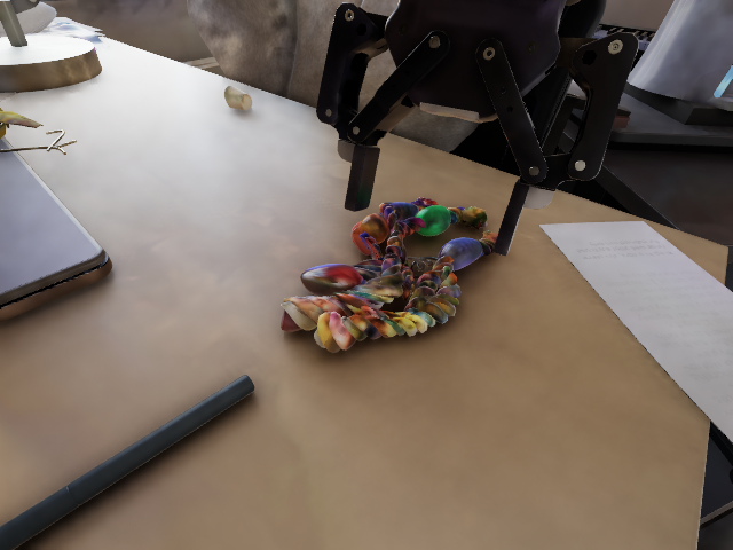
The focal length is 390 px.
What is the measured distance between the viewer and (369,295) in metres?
0.213

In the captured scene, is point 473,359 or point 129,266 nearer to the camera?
point 473,359

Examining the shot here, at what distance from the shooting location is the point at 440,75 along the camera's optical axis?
192 mm

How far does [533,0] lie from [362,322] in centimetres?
16.3

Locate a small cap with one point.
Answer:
(234, 100)

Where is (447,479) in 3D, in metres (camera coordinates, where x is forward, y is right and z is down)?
(0.162, 0.033, 0.084)

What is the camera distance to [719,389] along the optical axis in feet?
0.662

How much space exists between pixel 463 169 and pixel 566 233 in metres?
0.123

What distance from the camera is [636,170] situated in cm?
44.1

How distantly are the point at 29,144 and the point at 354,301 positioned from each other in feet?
1.263

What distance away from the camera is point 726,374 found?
209 mm

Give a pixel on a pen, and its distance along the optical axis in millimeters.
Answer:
(160, 441), 159 millimeters

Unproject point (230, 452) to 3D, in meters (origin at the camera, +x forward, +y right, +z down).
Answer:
(0.166, -0.057, 0.075)

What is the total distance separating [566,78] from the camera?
39.0cm

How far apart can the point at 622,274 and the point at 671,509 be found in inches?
6.11

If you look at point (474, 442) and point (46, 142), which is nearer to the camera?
point (474, 442)

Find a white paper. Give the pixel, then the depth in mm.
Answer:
[679, 323], 236 mm

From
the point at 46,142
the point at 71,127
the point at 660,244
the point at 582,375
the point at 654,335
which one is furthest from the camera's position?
the point at 71,127

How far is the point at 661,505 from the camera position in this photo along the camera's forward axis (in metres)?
0.159

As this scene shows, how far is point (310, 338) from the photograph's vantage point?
8.45 inches
